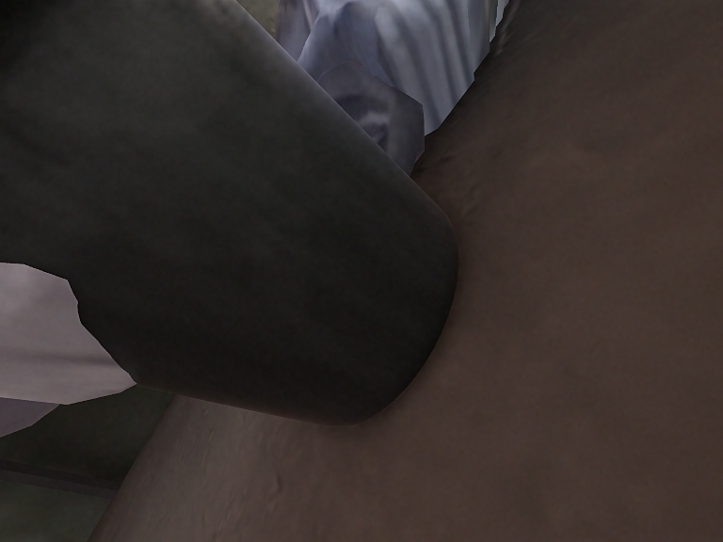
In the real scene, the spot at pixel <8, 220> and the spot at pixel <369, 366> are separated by 120 mm, point to point.
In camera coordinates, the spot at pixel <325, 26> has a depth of 203 mm.
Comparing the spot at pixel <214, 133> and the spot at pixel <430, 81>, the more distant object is the spot at pixel <430, 81>.
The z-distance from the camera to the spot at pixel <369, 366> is 130 mm.
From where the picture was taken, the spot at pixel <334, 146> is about 118 mm away.
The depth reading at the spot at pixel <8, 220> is 69 mm.
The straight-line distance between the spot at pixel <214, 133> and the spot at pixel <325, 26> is 170 mm.
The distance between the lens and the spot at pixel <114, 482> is 709 mm.
